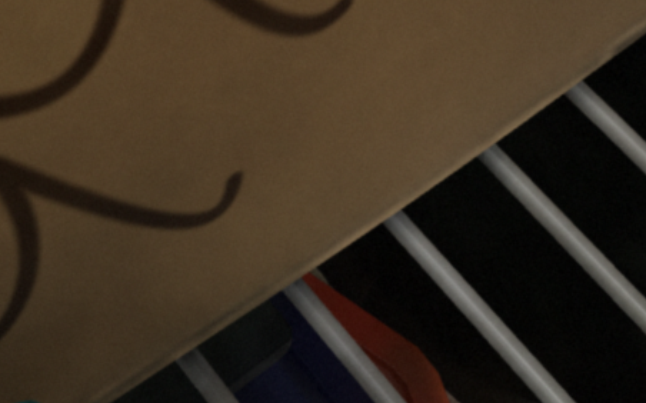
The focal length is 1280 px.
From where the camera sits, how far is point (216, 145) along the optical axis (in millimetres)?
142

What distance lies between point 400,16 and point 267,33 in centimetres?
2.3

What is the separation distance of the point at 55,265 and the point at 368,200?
0.198 feet

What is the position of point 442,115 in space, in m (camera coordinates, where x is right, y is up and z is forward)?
(0.017, 0.012, 0.181)

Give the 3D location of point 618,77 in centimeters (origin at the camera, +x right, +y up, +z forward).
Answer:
(14.1, 5.9, 61.6)

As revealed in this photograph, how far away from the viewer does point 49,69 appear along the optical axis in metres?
0.110

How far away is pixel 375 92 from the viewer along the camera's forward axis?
15.9 centimetres

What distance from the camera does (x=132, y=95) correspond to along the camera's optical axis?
0.122 metres

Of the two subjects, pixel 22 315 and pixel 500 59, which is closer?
pixel 22 315

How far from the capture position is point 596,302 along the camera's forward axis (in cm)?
56.9

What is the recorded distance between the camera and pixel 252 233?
16.8 centimetres

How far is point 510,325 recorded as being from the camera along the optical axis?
568 mm

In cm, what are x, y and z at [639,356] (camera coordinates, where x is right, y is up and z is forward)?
(13.7, -6.7, 56.4)

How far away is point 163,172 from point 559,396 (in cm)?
8.2

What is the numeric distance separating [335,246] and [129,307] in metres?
0.042

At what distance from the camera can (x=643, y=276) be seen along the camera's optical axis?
57.4 centimetres

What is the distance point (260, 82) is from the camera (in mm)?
137

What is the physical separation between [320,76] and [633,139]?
8.5 cm

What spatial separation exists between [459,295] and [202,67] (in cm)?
8.5
